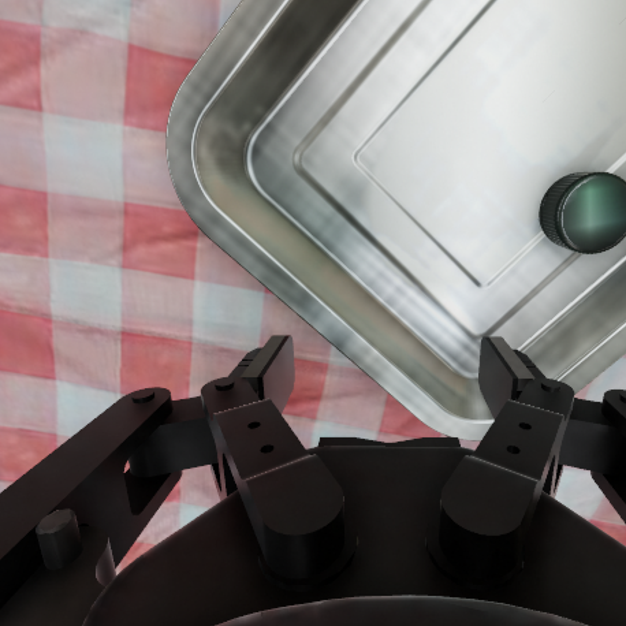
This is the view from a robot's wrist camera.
The point at (x=138, y=298) has a depth from the camera of 19.2 cm.
Of the point at (x=53, y=361) and the point at (x=264, y=250), the lower depth value goes to the point at (x=264, y=250).
The point at (x=248, y=597) and the point at (x=62, y=125) differ in depth, and the closer of them is the point at (x=248, y=597).
In this image, the depth of the point at (x=506, y=599) is roughly 5.1 cm.
